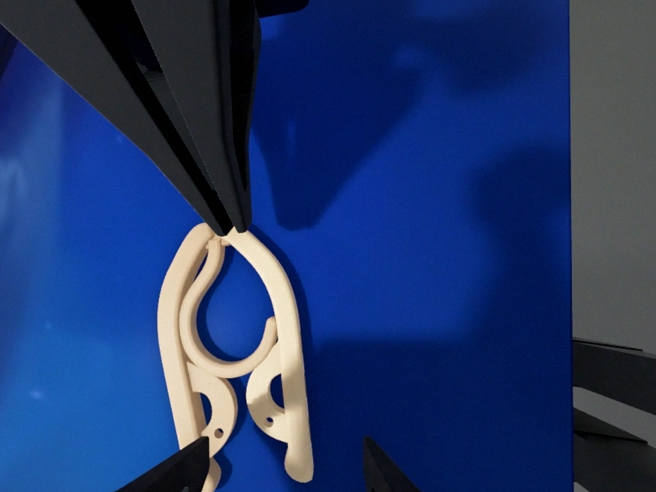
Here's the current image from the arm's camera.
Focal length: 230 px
I want the one farther from the camera, point column 276, row 310 or point column 215, row 134. -> point column 276, row 310
Estimate the distance that separates point column 243, row 180 and point column 215, row 134. -> 27 mm
does point column 249, row 184 exceed 200 mm in distance from the camera
True or false? -> false
camera to point column 243, row 180 distance pls -> 90 mm
Pick the nearer of point column 618, row 370 and point column 206, row 442. -> point column 206, row 442
